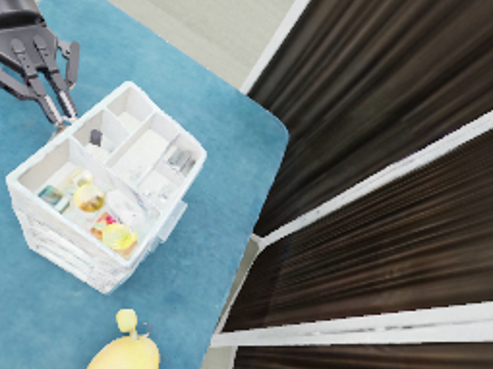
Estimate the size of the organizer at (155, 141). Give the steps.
Physical span ~ 30.6 cm
Opposite edges: (40, 253), (173, 120)
Span in pixels = sqrt((173 - 40)**2 + (253 - 120)**2) = 188 px
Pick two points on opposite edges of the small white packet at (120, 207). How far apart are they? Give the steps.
Physical span ~ 5.2 cm
Opposite edges: (106, 199), (142, 221)
Span in pixels = sqrt((142 - 106)**2 + (221 - 199)**2) = 42 px
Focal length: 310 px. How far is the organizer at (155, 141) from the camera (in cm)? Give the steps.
Distance from the camera = focal length * physical span / span in pixels = 310 * 30.6 / 188 = 50.5 cm
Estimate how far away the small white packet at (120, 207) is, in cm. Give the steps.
Distance from the camera = focal length * physical span / span in pixels = 310 * 5.2 / 42 = 38.4 cm
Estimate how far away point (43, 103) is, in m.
0.408
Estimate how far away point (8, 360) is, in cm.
45.1
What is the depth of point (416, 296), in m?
0.559
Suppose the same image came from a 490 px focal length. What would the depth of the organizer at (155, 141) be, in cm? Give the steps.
Distance from the camera = focal length * physical span / span in pixels = 490 * 30.6 / 188 = 79.8 cm
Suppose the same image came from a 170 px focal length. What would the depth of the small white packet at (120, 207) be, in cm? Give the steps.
Distance from the camera = focal length * physical span / span in pixels = 170 * 5.2 / 42 = 21.0 cm
